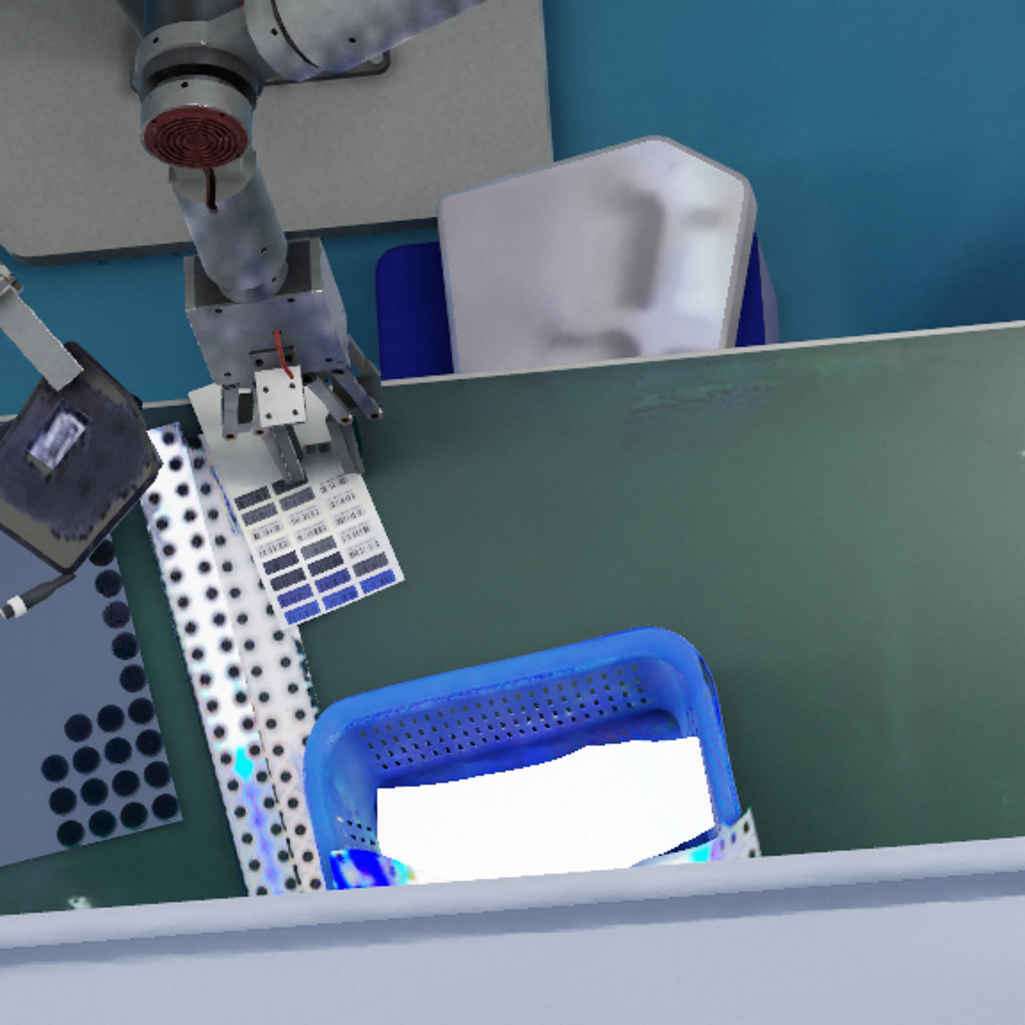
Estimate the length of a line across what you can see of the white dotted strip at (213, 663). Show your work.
Physical size ≈ 3.4 cm
Endpoints: (185, 670), (238, 657)
Size in pixels = √((238 − 185)² + (670 − 657)²) = 55 px
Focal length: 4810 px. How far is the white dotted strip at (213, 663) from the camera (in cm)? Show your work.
Depth = focal length × physical size ÷ size in pixels = 4810 × 3.4 ÷ 55 = 297.3 cm
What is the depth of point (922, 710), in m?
2.897
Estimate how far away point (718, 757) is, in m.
2.824
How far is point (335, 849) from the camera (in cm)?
285.1
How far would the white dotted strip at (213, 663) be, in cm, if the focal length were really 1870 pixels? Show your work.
Depth = focal length × physical size ÷ size in pixels = 1870 × 3.4 ÷ 55 = 115.6 cm
